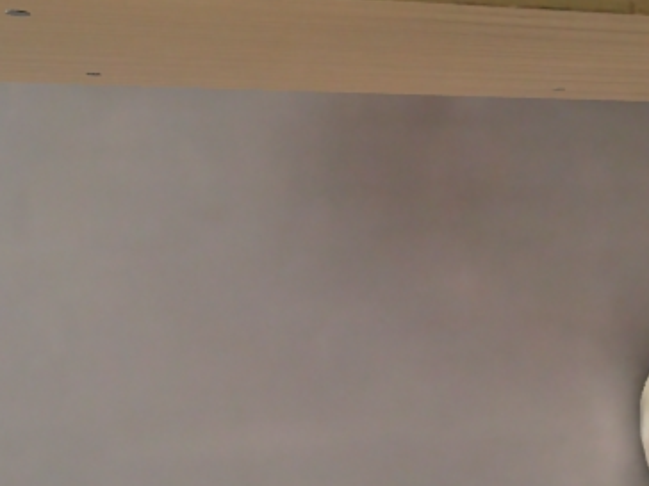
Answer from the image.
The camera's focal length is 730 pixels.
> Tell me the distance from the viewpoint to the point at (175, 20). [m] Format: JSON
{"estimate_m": 0.219}
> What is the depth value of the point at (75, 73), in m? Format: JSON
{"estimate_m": 0.335}
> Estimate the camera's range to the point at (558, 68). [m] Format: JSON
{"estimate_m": 0.296}
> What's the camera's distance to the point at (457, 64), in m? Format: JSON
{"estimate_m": 0.291}
